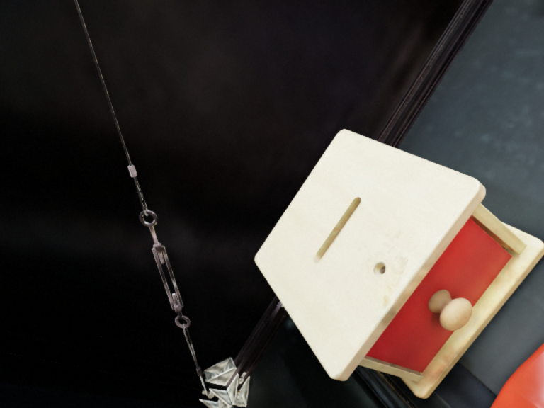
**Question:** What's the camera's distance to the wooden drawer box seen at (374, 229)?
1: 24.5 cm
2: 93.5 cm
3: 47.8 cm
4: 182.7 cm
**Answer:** 1

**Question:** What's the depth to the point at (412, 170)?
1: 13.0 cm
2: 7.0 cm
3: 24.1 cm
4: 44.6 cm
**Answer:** 3

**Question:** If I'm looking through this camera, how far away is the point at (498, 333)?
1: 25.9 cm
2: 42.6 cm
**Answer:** 1

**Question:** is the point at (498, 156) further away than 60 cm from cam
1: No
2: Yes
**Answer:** 1

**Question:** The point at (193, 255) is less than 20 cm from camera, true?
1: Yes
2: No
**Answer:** 2

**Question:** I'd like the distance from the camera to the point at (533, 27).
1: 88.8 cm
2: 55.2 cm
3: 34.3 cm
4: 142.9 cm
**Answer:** 3

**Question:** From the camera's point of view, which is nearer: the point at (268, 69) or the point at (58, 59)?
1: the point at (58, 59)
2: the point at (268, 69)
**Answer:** 1

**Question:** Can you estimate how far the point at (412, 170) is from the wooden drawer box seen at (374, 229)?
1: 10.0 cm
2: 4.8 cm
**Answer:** 2

